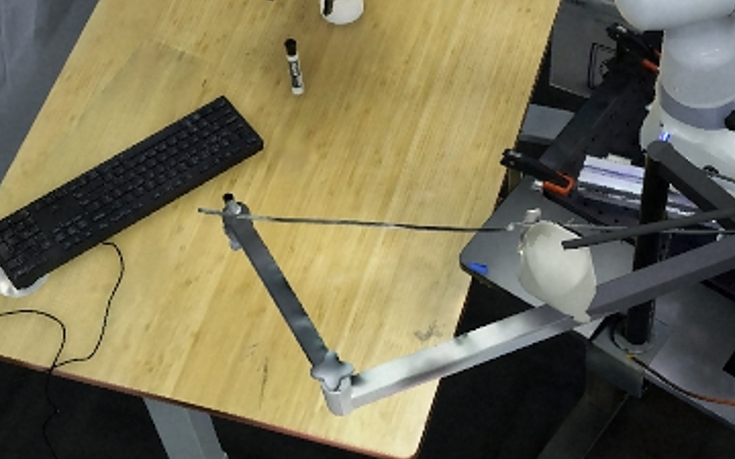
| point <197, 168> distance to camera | 2.23 meters |
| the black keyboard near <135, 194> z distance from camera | 2.20 meters |
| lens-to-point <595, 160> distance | 2.00 meters |
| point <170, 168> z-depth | 2.23 meters |
